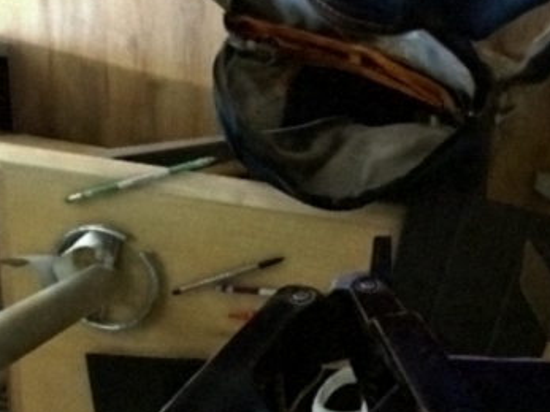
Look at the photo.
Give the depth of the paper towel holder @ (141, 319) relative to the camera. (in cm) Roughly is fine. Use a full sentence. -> From the viewpoint of this photo, the paper towel holder @ (141, 319) is 57 centimeters away.
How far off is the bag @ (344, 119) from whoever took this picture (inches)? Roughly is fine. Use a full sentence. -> The bag @ (344, 119) lies at roughly 18 inches from the camera.
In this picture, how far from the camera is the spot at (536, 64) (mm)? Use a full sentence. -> In camera coordinates, the spot at (536, 64) has a depth of 450 millimeters.
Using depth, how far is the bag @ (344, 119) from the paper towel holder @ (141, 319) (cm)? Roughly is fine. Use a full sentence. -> Taking depth into account, the bag @ (344, 119) and the paper towel holder @ (141, 319) are 34 centimeters apart.
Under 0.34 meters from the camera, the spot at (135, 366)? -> Nope.
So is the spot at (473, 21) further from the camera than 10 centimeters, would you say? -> Yep.
